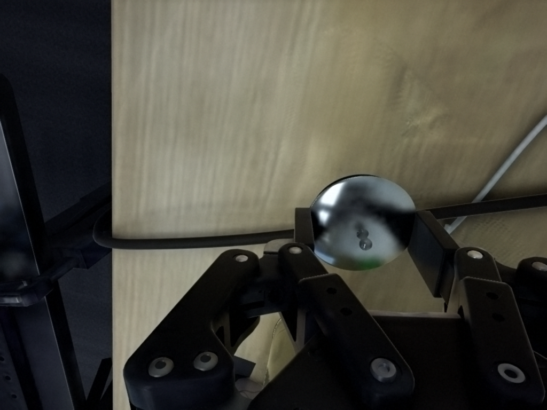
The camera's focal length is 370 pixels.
Please tell me whether the black power cable @ (179,244) or the white charging cable @ (530,137) is farther from the camera.
Answer: the black power cable
How much is the distance from the spot at pixel (273,346) to the white charging cable @ (530,137)?
Answer: 22.9 cm
Which is the closer of the two, the spot at pixel (358,279) or the spot at pixel (478,18)?
Answer: the spot at pixel (478,18)
Camera-to-spot at pixel (63,370) range?
Answer: 37.6 cm
How much extra distance from the camera does the spot at pixel (273,346) have compared with the spot at pixel (471,102)?
Answer: 6.4 cm
How far into the scene is the spot at pixel (46,265), counting from the camera?
Answer: 33.8 cm
